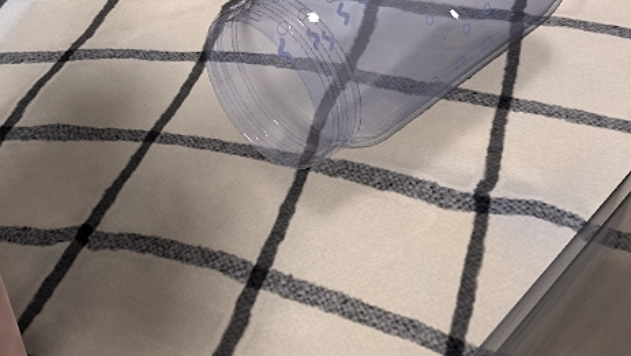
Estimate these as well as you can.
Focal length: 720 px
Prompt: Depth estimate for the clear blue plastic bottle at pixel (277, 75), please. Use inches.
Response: 11

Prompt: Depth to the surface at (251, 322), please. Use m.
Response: 0.22

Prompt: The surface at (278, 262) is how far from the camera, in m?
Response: 0.23

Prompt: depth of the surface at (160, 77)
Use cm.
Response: 30

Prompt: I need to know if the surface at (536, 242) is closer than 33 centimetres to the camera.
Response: Yep.

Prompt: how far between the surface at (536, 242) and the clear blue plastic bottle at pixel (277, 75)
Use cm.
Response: 11

